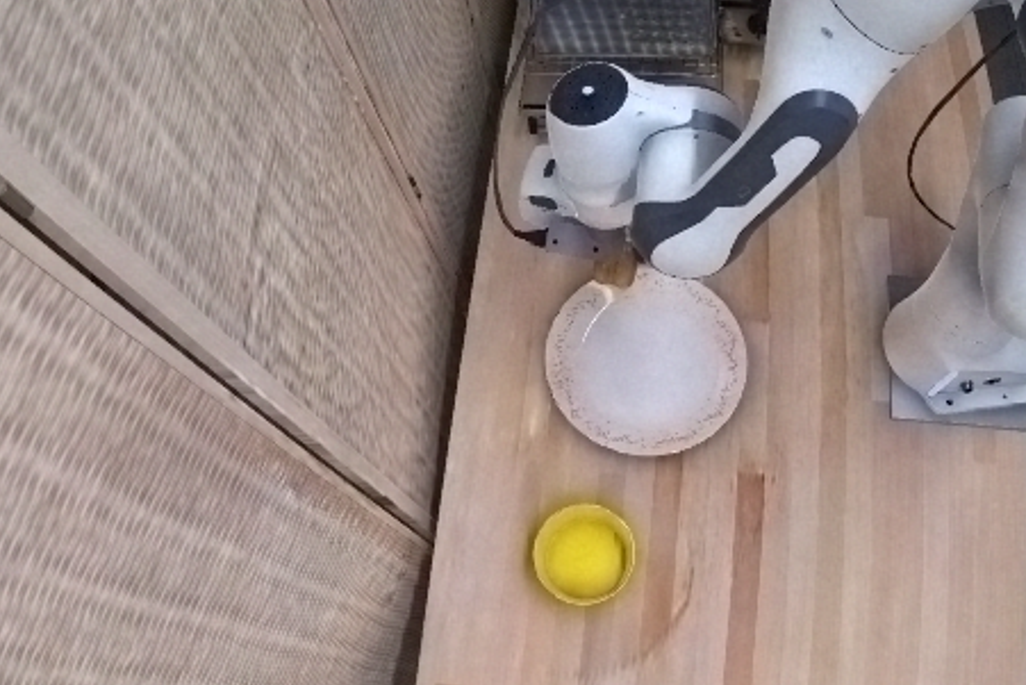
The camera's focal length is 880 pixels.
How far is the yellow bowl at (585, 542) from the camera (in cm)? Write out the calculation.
Physical size ≈ 11.8 cm
Edges: (548, 590), (619, 519)
Size in pixels = √((619 − 548)² + (590 − 519)²) = 100 px
Depth = focal length × physical size / size in pixels = 880 × 11.8 / 100 = 103.8 cm
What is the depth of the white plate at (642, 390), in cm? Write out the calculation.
Physical size ≈ 25.2 cm
Edges: (546, 360), (746, 360)
Size in pixels = 746 − 546 = 200 px
Depth = focal length × physical size / size in pixels = 880 × 25.2 / 200 = 110.9 cm
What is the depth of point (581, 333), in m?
1.124
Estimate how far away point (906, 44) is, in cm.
50.7
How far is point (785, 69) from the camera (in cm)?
55.8
